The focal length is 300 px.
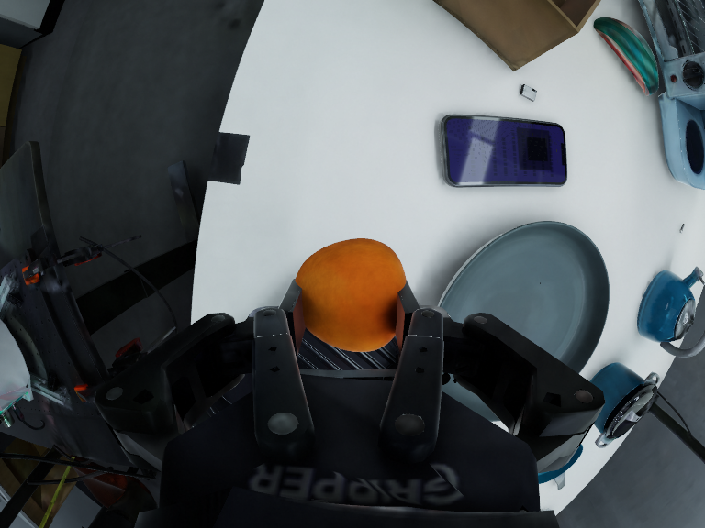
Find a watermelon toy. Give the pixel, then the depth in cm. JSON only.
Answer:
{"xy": [640, 75], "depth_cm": 21.5}

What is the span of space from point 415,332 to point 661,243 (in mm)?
520

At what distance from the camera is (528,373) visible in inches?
2.89

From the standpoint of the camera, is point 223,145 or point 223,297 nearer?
point 223,145

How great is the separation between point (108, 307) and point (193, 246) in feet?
1.48

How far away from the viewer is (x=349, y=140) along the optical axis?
0.27 metres

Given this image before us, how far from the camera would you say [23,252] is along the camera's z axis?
10.49 inches

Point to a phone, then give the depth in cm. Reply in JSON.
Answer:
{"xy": [511, 162], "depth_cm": 26.2}

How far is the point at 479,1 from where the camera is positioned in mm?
183

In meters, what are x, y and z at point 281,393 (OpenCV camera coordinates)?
(-0.015, 0.028, 0.061)

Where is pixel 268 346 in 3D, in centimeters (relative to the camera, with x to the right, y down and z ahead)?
(-2.3, 2.2, 7.9)

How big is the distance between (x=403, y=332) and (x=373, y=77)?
0.798ft

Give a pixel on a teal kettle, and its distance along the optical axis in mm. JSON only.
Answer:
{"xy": [662, 312], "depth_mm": 285}

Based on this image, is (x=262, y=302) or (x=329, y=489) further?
(x=262, y=302)

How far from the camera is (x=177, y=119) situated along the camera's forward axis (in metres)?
0.92

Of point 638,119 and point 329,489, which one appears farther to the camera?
point 638,119

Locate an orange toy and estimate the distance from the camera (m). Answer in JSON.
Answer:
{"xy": [353, 308], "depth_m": 0.125}

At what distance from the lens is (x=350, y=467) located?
0.05 meters

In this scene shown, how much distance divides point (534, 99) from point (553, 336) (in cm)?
28.7

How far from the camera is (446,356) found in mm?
103

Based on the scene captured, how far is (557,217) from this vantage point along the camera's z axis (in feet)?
0.95
